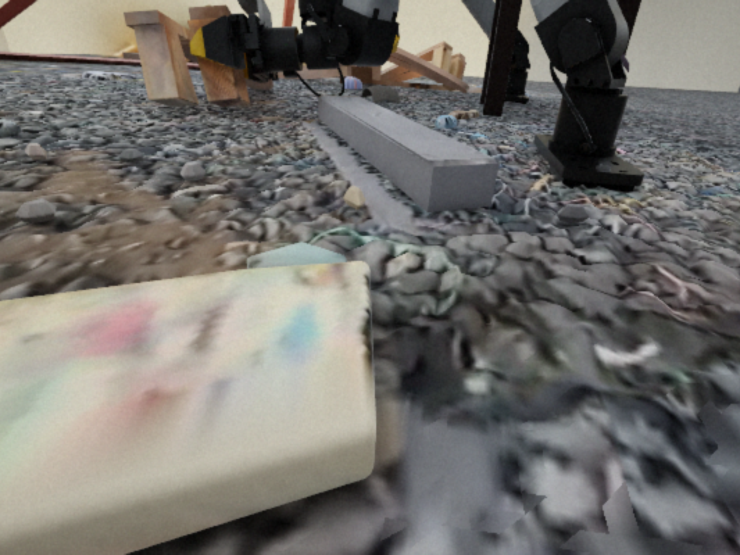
[request] Depth to the dark brown table at pixel (501, 64), please.
[reply] 749mm
[request] I'm trying to figure out how much farther back the gravel stone at pixel (40, 208) is than point (68, 378). Any idea?
[reply] 133mm
[request] Quick one: depth of point (290, 464)?
[reply] 93mm
[request] Find the depth of point (701, 454).
[reply] 122mm
